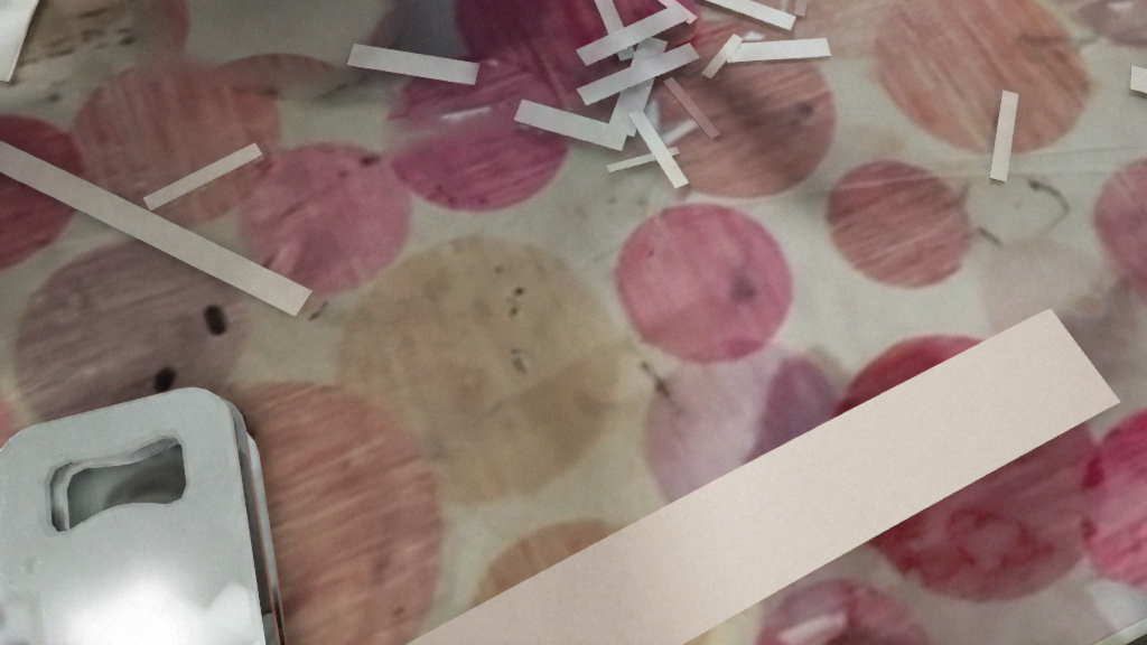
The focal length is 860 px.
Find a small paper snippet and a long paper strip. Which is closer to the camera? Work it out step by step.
Small paper snippet: at (403, 63), depth: about 23.5 cm
Long paper strip: at (660, 579), depth: about 18.8 cm
Comparison: 18.8 < 23.5
Closer: long paper strip
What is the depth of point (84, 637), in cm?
16.7
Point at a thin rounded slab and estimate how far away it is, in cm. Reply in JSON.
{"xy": [239, 424], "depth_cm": 18.9}
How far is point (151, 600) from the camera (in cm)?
17.0
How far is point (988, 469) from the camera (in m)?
0.20
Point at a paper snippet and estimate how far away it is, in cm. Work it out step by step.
Pixel: (574, 124)
Edges: (517, 109), (624, 140)
Apparent size = sqrt((624 - 517)^2 + (140 - 109)^2) = 111 px
True size: about 3.0 cm
Depth = focal length * true size / apparent size = 860 * 3.0 / 111 = 23.2 cm
